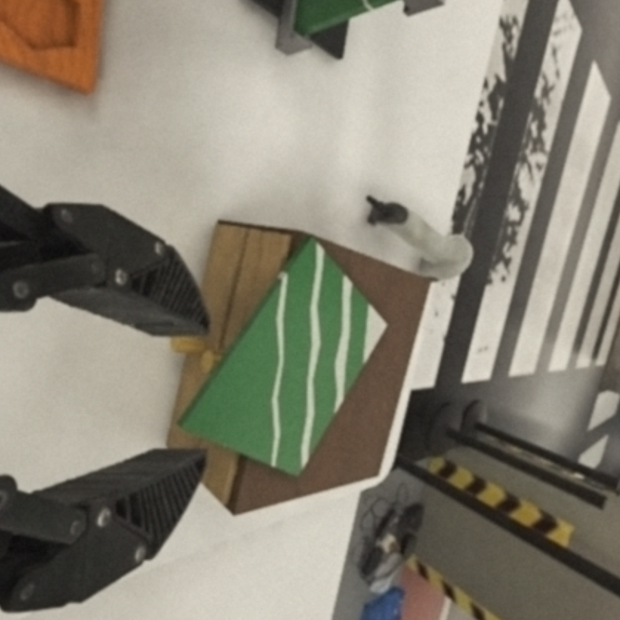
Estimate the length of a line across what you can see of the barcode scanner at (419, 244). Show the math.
Physical size ≈ 14.5 cm
Opposite edges: (368, 217), (465, 269)
Apparent size = sqrt((465 - 368)^2 + (269 - 217)^2) = 110 px
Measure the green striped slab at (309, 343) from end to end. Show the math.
Physical size ≈ 14.9 cm
Opposite edges: (236, 451), (352, 283)
Apparent size = sqrt((352 - 236)^2 + (451 - 283)^2) = 204 px
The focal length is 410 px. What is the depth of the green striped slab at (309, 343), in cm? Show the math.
Distance = focal length * physical size / apparent size = 410 * 14.9 / 204 = 29.9 cm
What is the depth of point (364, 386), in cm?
37.8
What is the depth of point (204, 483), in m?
0.320
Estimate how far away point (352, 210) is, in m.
0.480
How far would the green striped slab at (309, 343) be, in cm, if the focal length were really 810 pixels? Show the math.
Distance = focal length * physical size / apparent size = 810 * 14.9 / 204 = 59.2 cm
